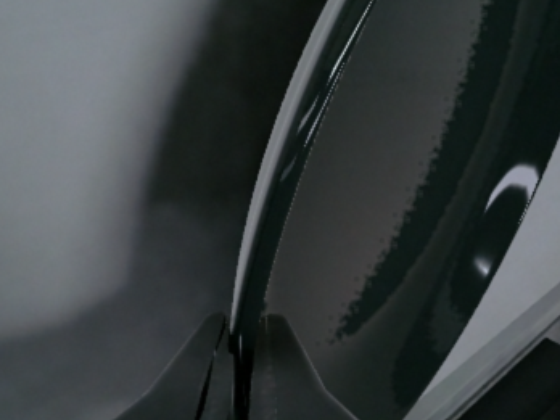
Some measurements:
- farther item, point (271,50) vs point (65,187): point (271,50)
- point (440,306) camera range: 23.8 centimeters
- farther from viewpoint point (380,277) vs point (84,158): point (380,277)
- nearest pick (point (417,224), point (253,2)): point (253,2)
